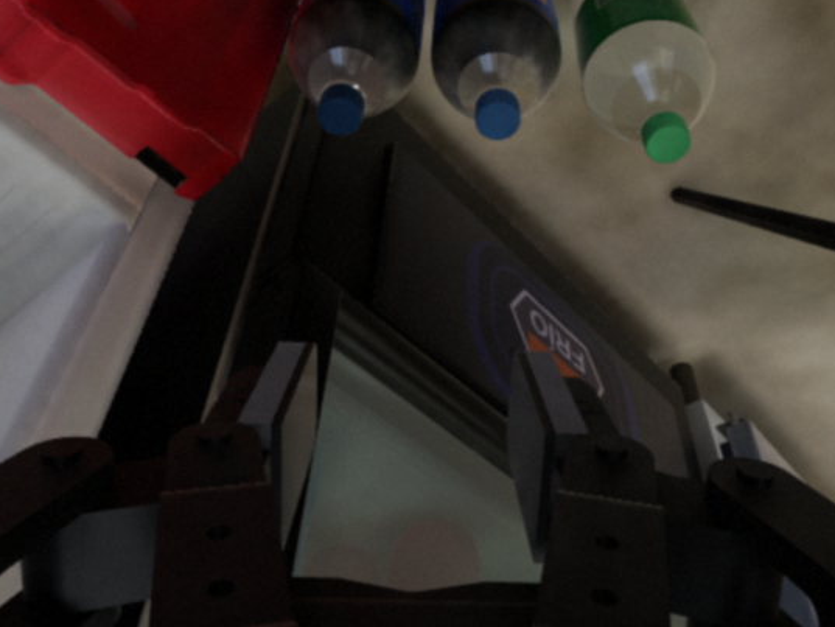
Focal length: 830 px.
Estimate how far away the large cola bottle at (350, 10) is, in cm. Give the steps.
True size ~ 9.3 cm
Edge pixels: (298, 5), (424, 19)
Size in the image = sqrt((424 - 298)**2 + (19 - 5)**2) = 127 px
Depth = focal length * true size / size in the image = 830 * 9.3 / 127 = 60.8 cm
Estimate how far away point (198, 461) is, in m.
0.107
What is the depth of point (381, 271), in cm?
62.0
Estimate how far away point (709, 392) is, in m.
1.232
